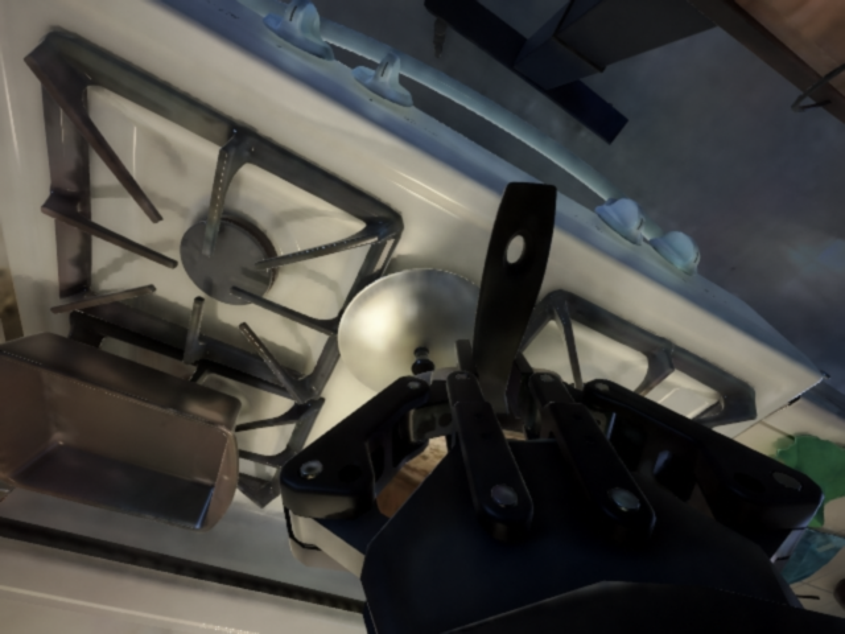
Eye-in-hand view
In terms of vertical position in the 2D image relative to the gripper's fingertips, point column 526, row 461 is further down.
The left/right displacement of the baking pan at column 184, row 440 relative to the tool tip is 0.310 metres to the left.
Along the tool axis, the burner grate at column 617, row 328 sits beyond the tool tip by 0.130 metres.
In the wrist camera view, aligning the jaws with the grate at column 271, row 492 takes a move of 0.250 metres to the left and 0.315 metres down.
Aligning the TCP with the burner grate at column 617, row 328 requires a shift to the right.
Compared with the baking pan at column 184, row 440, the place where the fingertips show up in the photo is higher.
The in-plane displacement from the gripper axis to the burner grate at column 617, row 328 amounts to 0.147 metres to the right and 0.036 metres down.
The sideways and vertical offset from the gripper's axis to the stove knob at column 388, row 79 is 0.061 metres to the left and 0.165 metres up.
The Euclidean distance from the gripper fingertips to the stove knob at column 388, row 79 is 0.232 metres.
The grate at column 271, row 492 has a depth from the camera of 0.465 metres.
